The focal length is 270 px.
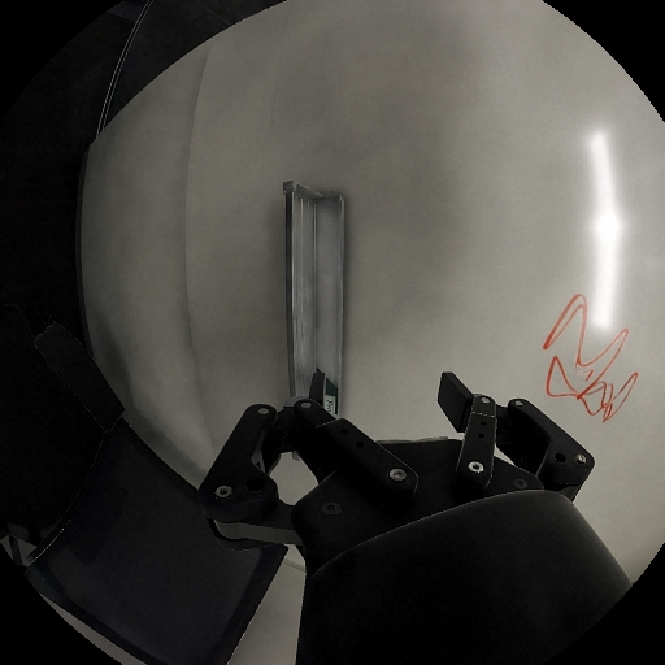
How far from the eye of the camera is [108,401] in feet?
1.526

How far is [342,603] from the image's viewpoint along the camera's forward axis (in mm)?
29

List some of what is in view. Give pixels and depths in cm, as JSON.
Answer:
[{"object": "red marker stroke", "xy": [548, 394], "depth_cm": 23.2}, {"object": "silver whiteboard tray", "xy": [303, 204], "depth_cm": 26.0}]

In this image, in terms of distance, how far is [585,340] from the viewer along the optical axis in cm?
20.3

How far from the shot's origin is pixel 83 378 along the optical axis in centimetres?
38.4

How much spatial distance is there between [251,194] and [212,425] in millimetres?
411

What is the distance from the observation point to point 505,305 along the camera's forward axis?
236 mm

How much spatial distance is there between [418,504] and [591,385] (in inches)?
12.20

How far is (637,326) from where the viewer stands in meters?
0.167

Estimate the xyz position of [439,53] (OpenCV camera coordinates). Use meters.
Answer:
(0.126, -0.329, 0.178)

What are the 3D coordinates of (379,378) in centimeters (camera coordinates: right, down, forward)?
(5.5, 5.4, 30.9)

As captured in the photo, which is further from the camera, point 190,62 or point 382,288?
point 190,62

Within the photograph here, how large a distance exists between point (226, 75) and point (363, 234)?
0.386 meters

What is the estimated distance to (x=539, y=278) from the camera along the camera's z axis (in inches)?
8.45

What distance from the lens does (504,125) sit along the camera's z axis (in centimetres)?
18.4

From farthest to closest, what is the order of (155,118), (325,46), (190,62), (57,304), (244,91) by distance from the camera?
(57,304) → (155,118) → (190,62) → (244,91) → (325,46)

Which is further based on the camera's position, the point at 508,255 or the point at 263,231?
the point at 263,231

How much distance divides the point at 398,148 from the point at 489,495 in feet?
0.993
